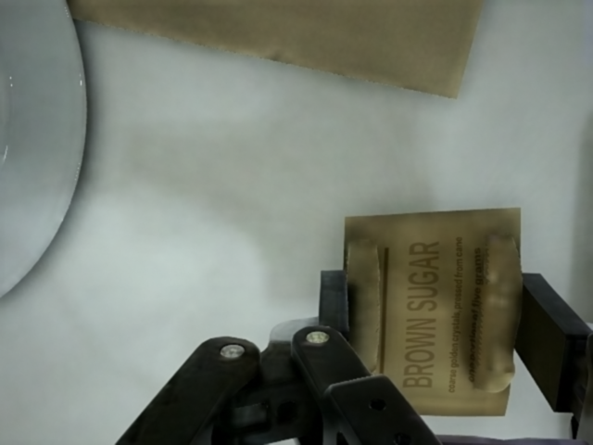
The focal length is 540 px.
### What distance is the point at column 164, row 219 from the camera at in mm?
202 mm

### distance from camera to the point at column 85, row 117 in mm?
190 mm

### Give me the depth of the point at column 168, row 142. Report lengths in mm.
196 mm

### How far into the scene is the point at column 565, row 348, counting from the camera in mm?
126 mm

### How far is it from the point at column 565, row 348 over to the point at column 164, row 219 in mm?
138 mm

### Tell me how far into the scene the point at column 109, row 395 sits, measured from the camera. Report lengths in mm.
218 mm

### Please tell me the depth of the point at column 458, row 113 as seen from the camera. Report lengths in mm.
189 mm

